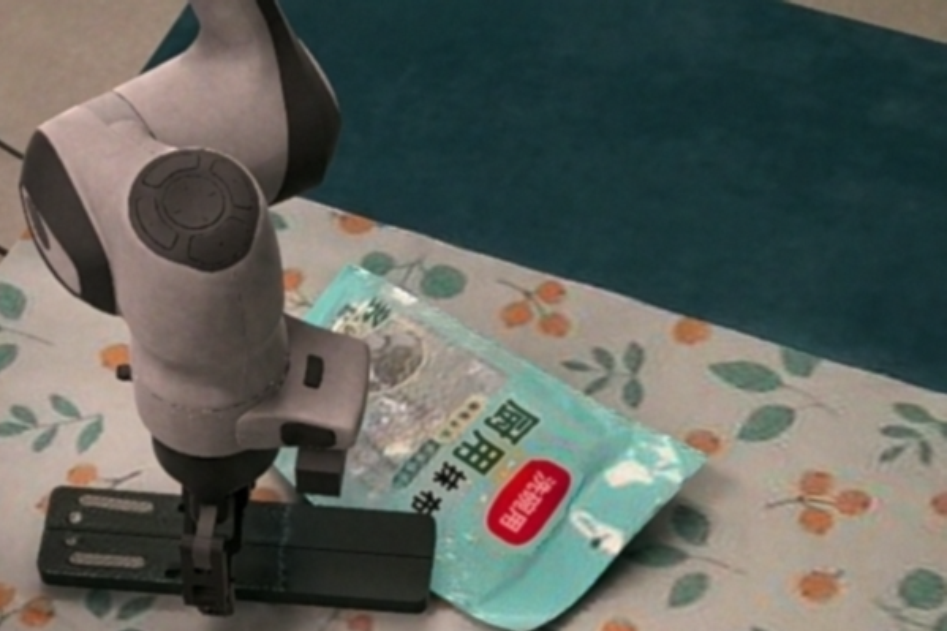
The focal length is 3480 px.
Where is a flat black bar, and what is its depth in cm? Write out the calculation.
Position in the image: (274, 541)
Edge pixels: (330, 607), (338, 506)
Size in pixels = √((338 - 330)² + (607 - 506)²) = 101 px
Actual size ≈ 6.4 cm
Depth = focal length × actual size / size in pixels = 3480 × 6.4 / 101 = 220.5 cm
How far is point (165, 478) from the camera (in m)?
2.16
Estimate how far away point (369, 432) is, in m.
2.14
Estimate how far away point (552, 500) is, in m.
2.11
